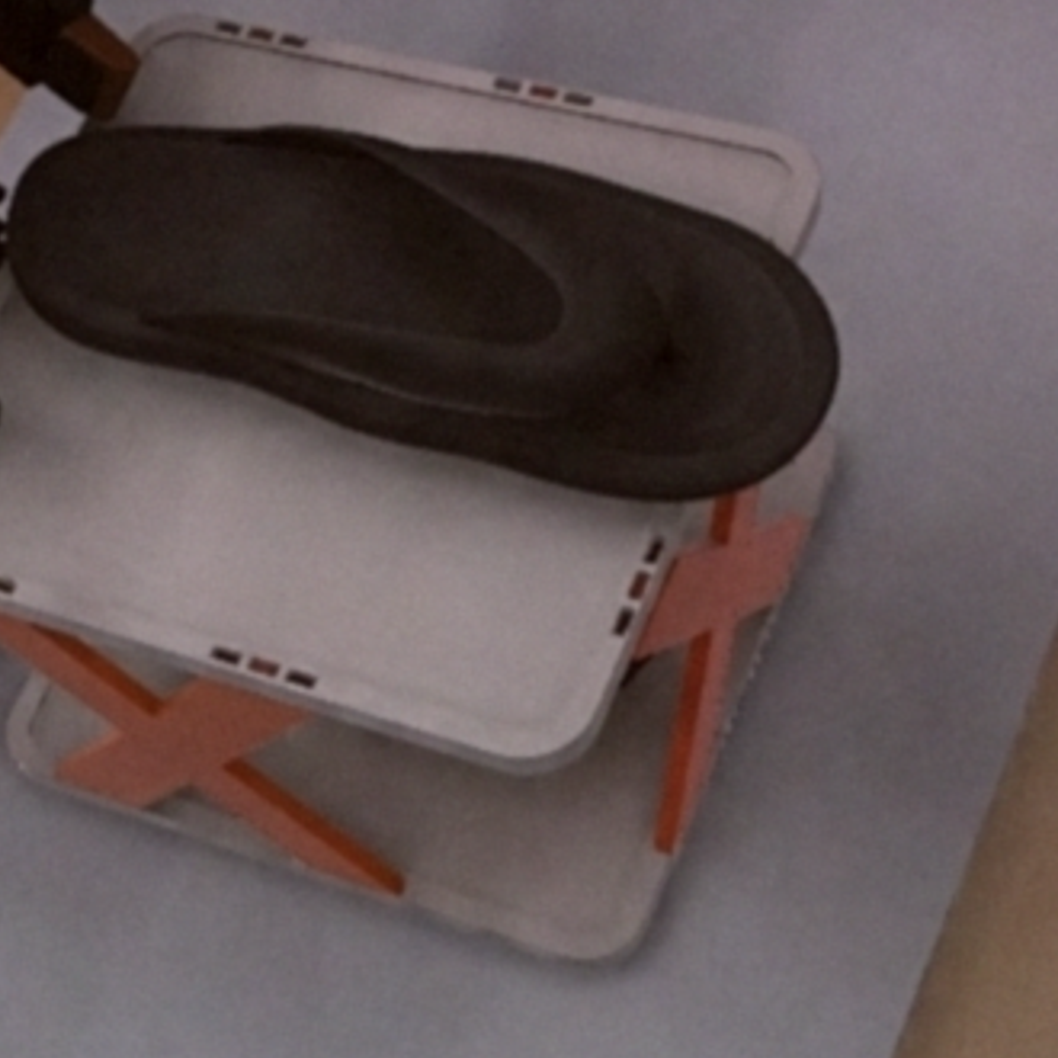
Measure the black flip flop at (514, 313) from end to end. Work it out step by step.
Real size ≈ 28.4 cm
Edge pixels: (16, 185), (832, 396)
Size in the image = sqrt((832 - 16)^2 + (396 - 185)^2) = 843 px
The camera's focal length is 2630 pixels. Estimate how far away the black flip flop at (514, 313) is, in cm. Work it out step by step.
Distance = focal length * real size / size in the image = 2630 * 28.4 / 843 = 88.6 cm
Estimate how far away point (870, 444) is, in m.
1.002
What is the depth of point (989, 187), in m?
1.046
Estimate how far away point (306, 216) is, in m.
0.868
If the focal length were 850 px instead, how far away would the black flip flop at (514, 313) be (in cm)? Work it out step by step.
Distance = focal length * real size / size in the image = 850 * 28.4 / 843 = 28.6 cm
